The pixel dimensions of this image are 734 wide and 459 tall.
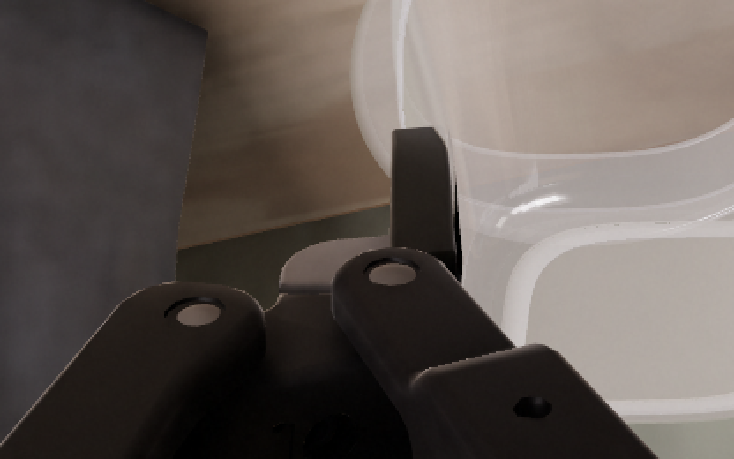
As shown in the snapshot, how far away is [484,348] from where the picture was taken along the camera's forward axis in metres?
0.108

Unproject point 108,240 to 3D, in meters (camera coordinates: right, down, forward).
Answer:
(-0.052, 0.002, 0.253)

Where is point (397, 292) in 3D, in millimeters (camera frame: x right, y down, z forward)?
(3, 6, 117)

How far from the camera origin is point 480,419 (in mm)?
93

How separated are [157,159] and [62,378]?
0.171m

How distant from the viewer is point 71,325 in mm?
236

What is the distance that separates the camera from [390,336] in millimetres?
110

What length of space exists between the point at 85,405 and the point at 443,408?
0.096 ft

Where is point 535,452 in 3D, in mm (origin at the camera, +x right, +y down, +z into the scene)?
(12, 16, 89)

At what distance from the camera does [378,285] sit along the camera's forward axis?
4.65 inches

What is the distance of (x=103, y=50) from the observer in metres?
0.281

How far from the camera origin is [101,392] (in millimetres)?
104

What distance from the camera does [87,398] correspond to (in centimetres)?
10.3

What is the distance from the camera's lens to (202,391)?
0.107 metres
